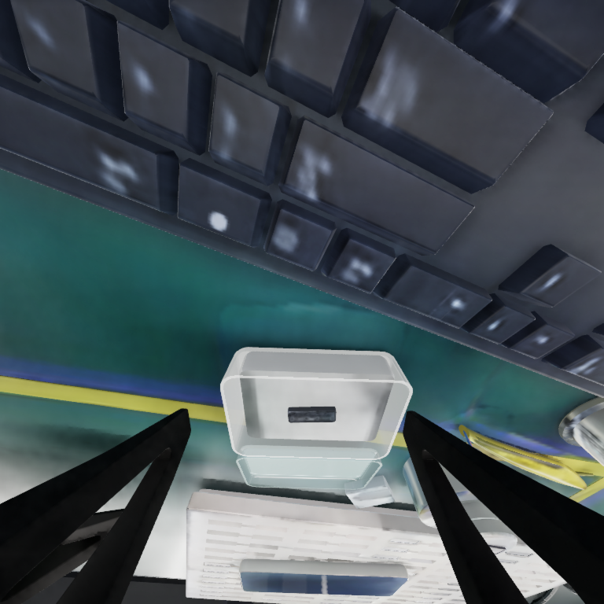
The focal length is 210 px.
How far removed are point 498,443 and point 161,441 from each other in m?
0.200

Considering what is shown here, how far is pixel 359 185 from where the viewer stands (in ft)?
0.172

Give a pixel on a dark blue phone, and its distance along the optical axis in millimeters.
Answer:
(381, 584), 205 millimeters

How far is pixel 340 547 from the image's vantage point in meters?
0.186

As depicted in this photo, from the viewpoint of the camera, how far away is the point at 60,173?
0.201 feet

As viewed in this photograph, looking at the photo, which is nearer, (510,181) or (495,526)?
(510,181)

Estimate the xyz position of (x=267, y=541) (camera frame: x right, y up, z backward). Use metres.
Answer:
(-0.029, -0.205, -0.180)

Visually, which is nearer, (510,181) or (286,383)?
(510,181)

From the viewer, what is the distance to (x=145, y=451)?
0.227ft

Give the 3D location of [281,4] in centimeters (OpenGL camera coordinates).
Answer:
(-0.4, 5.3, -3.7)

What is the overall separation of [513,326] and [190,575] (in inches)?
14.58

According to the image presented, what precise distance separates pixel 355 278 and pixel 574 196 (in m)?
0.060

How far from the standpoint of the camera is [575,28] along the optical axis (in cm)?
3.6

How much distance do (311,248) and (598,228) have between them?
8.2cm

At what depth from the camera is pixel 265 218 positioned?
0.064m

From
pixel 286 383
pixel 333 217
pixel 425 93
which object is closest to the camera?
pixel 425 93

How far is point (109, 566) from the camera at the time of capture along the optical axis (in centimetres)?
6.1

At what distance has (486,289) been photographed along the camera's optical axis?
0.073 m
